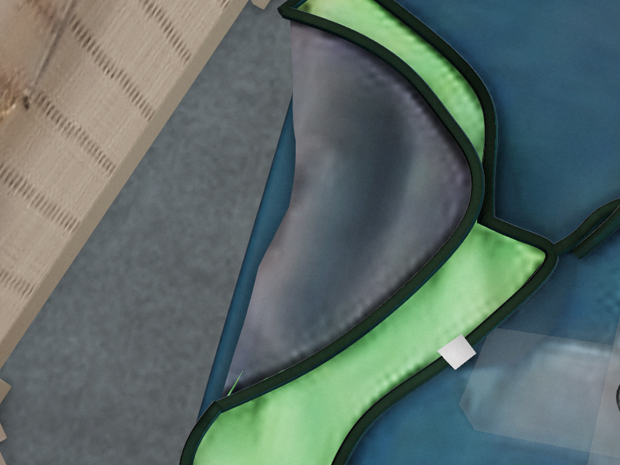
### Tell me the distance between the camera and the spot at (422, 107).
Approximately 78.5 centimeters.

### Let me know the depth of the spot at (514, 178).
About 78.6 centimeters from the camera.

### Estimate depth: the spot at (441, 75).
80.0 centimeters.

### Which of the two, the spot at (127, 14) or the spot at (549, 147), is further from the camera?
The spot at (127, 14), I'd say.

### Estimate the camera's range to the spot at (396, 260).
Close to 76.1 centimeters.

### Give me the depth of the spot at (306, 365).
It's roughly 75.6 centimeters from the lens.

